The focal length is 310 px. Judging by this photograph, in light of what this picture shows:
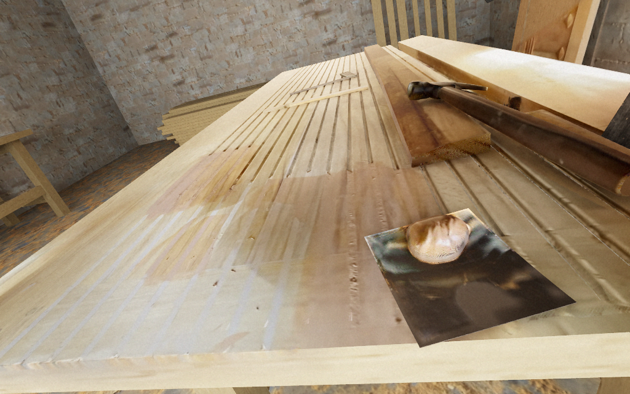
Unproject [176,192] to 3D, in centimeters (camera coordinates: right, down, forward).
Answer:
(-22.6, -0.7, 50.4)

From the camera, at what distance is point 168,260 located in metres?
0.326

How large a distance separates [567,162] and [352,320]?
0.232 meters

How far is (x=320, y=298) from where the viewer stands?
228 mm

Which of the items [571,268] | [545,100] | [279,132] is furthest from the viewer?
[279,132]

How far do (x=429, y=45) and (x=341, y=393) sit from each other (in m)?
1.376

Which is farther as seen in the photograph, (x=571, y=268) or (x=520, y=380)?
(x=520, y=380)

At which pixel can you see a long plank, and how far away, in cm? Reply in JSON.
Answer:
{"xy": [440, 120], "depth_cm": 43.2}

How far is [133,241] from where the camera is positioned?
0.389m

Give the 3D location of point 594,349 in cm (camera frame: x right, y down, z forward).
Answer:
(15.0, 8.2, 16.6)

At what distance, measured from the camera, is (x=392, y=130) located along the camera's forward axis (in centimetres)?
51.5

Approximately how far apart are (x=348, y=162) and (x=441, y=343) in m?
0.302

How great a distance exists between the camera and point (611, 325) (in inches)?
6.40

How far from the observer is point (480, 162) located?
0.352 meters

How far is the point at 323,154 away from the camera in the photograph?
496 millimetres

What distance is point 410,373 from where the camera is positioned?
0.194 meters

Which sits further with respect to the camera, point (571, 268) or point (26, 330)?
point (26, 330)

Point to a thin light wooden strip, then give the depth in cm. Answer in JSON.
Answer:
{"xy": [287, 106], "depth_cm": 90.4}

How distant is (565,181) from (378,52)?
4.021 feet
